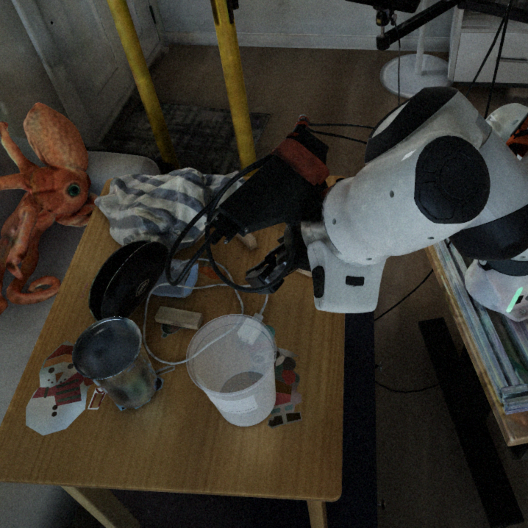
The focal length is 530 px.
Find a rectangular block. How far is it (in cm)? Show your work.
Position in the image: (180, 316)
Endpoints: (156, 313), (201, 322)
Size in pixels = sqrt((201 - 156)^2 + (322 - 313)^2) = 46 px
Actual size ≈ 7.8 cm
Depth = focal length * actual size / size in pixels = 530 * 7.8 / 46 = 89.9 cm
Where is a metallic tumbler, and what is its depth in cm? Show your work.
Position in the image: (119, 350)
Endpoints: (85, 329), (156, 388)
Size in pixels = sqrt((156 - 85)^2 + (388 - 329)^2) = 92 px
Actual size ≈ 13.8 cm
Depth = focal length * actual size / size in pixels = 530 * 13.8 / 92 = 79.5 cm
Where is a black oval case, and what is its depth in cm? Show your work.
Position in the image: (140, 257)
Endpoints: (95, 319), (154, 241)
Size in pixels = sqrt((154 - 95)^2 + (319 - 241)^2) = 98 px
Actual size ≈ 16.0 cm
Depth = focal length * actual size / size in pixels = 530 * 16.0 / 98 = 86.5 cm
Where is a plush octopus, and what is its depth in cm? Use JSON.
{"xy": [63, 179], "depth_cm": 164.3}
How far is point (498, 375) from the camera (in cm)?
100.6
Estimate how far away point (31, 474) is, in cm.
73.8
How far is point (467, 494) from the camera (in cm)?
153.7
